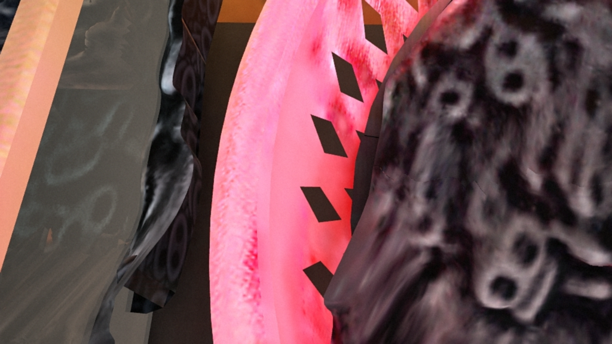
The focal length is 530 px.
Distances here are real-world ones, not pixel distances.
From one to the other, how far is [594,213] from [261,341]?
81 millimetres

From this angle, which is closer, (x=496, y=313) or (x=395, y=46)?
(x=496, y=313)

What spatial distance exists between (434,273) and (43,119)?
92 mm

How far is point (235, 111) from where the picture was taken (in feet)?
0.416

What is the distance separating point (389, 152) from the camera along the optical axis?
0.150 meters

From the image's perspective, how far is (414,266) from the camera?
0.420 feet

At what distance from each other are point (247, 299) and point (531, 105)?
0.094m

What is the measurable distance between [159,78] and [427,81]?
0.090 metres

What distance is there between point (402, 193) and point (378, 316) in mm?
37

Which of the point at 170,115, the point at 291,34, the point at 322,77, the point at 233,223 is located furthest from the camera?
the point at 170,115

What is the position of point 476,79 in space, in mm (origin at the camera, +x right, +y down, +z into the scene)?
(51, -28, 158)

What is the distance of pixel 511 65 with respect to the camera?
15.3cm

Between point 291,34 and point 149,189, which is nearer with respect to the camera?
point 291,34

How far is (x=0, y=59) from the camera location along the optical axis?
0.078 metres

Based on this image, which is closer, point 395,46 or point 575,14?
point 575,14

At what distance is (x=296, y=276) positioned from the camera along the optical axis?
129 millimetres

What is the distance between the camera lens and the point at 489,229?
4.91 inches

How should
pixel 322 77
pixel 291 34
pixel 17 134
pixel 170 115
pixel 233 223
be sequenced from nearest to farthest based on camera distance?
pixel 17 134 → pixel 233 223 → pixel 291 34 → pixel 322 77 → pixel 170 115

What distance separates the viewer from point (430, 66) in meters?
0.166

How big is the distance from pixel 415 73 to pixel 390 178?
0.136 ft

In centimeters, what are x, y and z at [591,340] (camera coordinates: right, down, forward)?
(6.4, 3.8, 11.8)

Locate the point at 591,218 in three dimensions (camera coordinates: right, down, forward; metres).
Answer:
(0.065, 0.011, 0.121)

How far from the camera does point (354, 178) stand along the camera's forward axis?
6.62 inches
